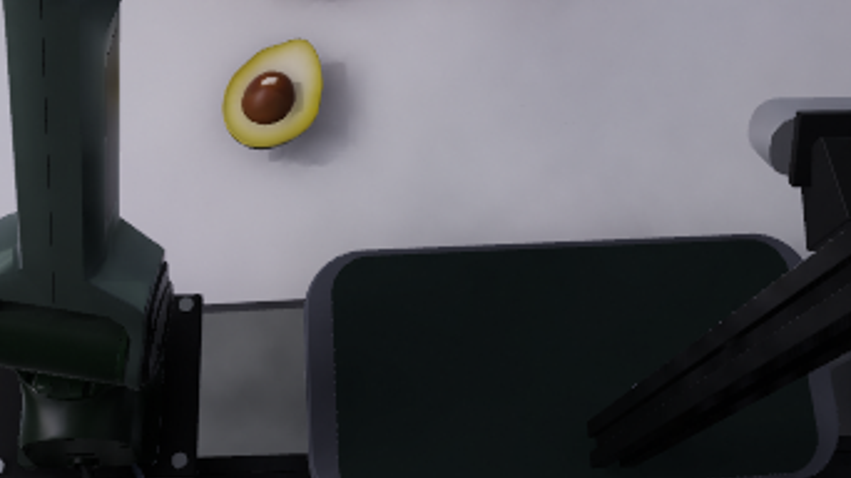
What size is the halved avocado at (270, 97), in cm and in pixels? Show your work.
Actual size ≈ 7.3 cm
Edges: (221, 114), (322, 80)
Size in the image = √((322 − 221)² + (114 − 80)²) = 107 px
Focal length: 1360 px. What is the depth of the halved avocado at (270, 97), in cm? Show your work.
Distance = focal length × actual size ÷ size in the image = 1360 × 7.3 ÷ 107 = 92.8 cm
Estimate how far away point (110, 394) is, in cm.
73.5
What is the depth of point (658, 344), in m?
0.92
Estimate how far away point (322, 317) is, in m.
0.89
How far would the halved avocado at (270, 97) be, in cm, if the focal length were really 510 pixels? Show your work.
Distance = focal length × actual size ÷ size in the image = 510 × 7.3 ÷ 107 = 34.8 cm
